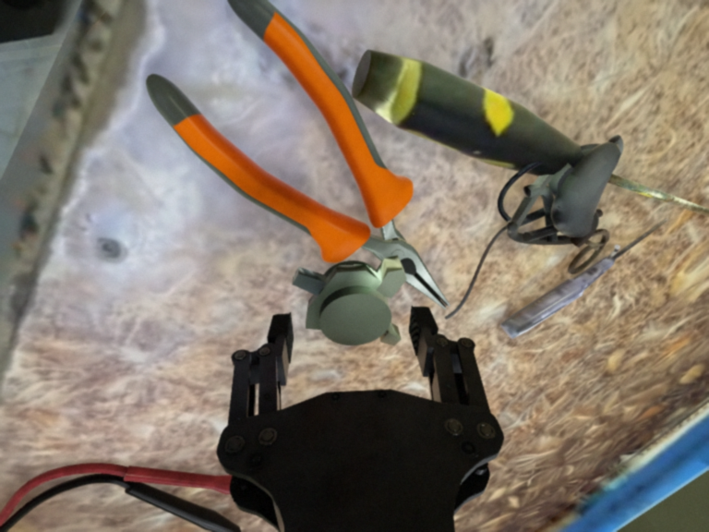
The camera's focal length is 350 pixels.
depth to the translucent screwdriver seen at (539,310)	235 mm
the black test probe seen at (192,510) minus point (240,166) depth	128 mm
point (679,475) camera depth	386 mm
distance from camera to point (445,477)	99 mm
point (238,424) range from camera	113 mm
